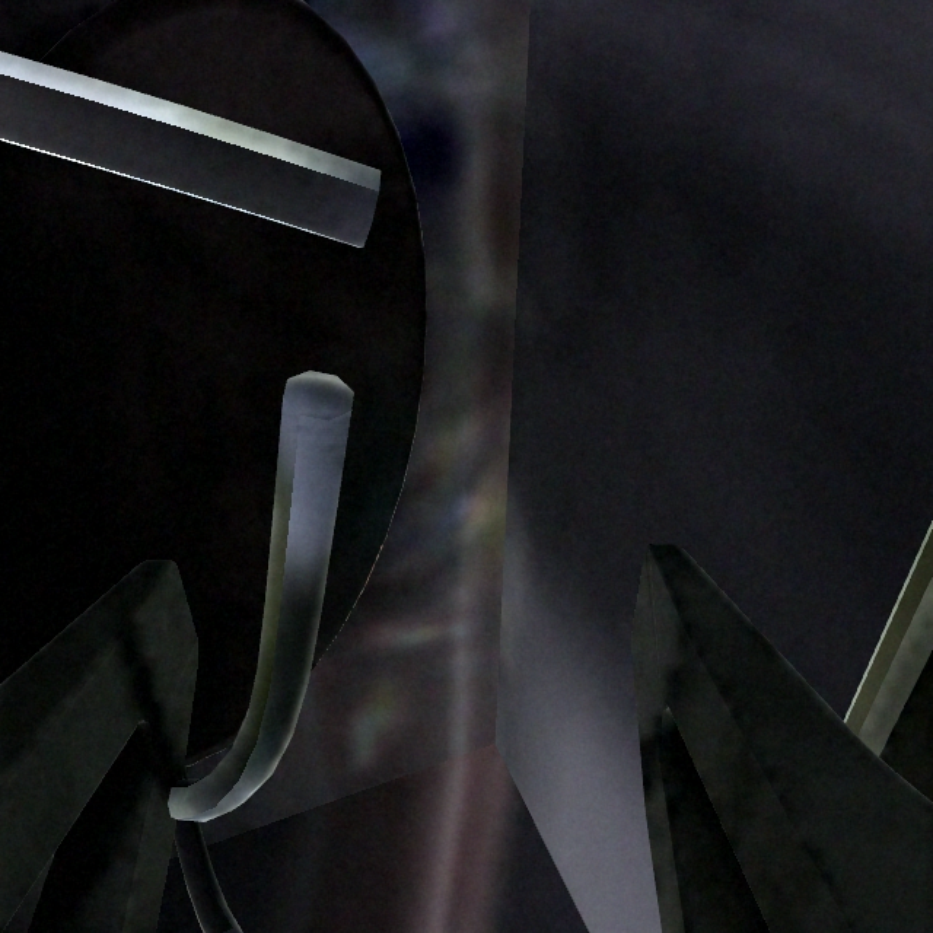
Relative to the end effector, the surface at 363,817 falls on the left.
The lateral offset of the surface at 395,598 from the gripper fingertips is one centimetre left.
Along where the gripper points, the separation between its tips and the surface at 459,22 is eight centimetres.
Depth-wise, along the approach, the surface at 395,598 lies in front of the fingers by seven centimetres.
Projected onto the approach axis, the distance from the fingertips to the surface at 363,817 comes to six centimetres.
